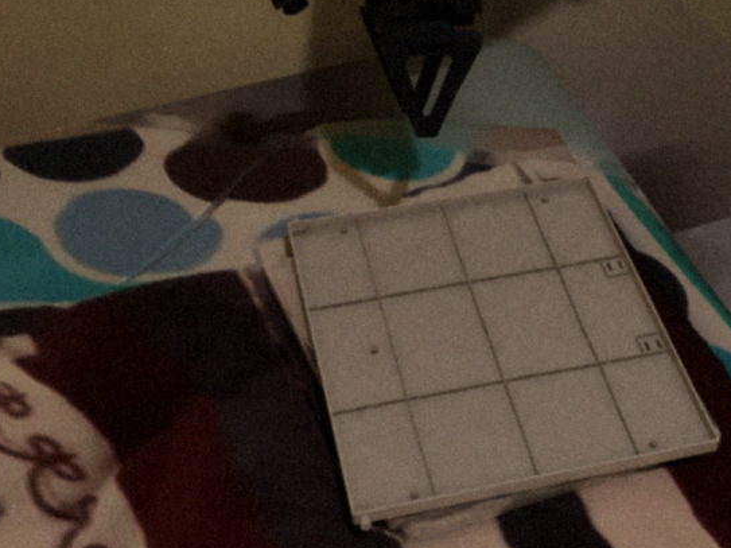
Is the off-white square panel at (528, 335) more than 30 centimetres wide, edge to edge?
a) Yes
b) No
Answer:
b)
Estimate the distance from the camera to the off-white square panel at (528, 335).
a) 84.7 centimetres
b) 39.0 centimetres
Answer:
a)
